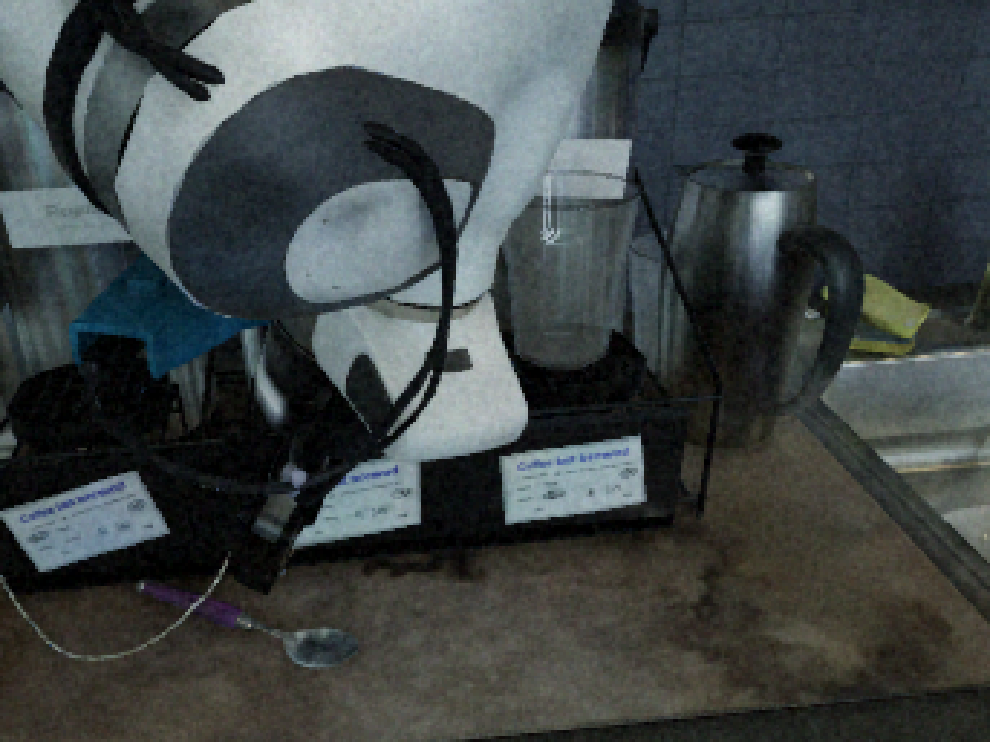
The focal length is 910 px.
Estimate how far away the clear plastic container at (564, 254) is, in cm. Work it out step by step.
Physical size ~ 14.1 cm
Opposite edges: (539, 366), (583, 170)
Apparent size = sqrt((583 - 539)**2 + (366 - 170)**2) = 201 px
Distance from the camera = focal length * physical size / apparent size = 910 * 14.1 / 201 = 63.8 cm
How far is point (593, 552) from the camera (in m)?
0.635
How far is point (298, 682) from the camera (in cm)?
54.2
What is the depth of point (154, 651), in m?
0.572
